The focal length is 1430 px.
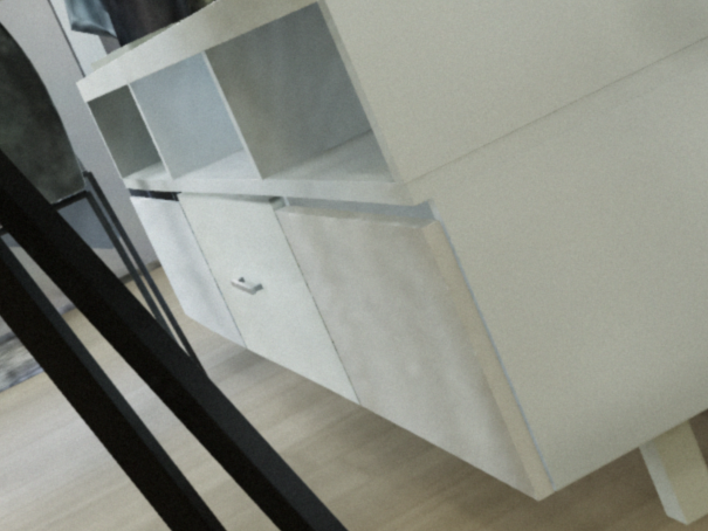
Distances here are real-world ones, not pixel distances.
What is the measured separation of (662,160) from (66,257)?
1.717 ft

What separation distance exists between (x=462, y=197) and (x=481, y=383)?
16.4 centimetres

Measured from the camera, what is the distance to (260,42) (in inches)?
65.65

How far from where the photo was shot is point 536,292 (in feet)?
4.005

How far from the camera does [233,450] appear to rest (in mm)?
1240

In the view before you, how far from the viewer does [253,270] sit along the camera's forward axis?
1979 mm

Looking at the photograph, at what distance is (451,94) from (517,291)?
0.580 feet

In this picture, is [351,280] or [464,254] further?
[351,280]

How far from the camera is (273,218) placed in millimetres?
1715

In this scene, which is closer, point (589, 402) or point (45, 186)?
point (589, 402)

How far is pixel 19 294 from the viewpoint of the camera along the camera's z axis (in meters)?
1.567

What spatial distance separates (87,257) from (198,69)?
1.030m

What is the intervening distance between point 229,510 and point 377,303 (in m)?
0.582

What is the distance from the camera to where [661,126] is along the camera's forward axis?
1.243 m

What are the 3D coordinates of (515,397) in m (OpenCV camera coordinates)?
(0.138, 0.113, 1.227)

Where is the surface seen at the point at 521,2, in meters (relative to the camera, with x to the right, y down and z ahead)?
(0.140, -0.219, 1.199)

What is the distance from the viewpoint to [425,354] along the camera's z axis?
1.363m

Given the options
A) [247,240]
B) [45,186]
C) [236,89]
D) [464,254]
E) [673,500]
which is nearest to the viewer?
[464,254]

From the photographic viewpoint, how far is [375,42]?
1166 millimetres

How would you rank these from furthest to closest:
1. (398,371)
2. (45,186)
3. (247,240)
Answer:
(45,186), (247,240), (398,371)

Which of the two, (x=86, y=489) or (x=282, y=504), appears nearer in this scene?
(x=282, y=504)

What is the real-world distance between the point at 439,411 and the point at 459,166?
0.311m

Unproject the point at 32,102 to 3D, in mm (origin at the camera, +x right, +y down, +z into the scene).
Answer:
(-495, -251, 2188)
